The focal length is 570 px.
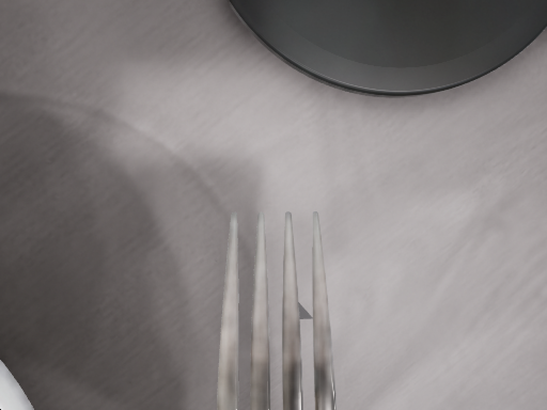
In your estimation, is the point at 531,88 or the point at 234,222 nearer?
the point at 234,222

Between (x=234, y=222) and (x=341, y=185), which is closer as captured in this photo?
(x=234, y=222)

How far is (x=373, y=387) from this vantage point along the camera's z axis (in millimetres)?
179

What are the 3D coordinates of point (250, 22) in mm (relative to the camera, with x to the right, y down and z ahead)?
(-7, -53, 164)

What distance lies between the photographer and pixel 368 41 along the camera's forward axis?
0.166 metres

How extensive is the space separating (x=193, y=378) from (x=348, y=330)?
0.050 m

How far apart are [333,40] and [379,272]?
0.072m

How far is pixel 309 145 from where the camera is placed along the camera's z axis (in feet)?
0.571

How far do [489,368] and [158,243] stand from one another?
0.366ft

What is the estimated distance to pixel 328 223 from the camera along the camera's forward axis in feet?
0.576

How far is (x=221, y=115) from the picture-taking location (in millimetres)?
172

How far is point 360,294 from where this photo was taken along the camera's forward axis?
17.7 centimetres

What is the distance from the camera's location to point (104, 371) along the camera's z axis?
0.573ft

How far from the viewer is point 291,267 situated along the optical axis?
121 millimetres

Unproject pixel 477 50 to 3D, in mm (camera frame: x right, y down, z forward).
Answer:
(60, -46, 168)

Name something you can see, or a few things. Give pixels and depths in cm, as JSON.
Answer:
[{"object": "silver fork", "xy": [260, 381], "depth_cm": 11.5}]

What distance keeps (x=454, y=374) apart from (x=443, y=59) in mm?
98
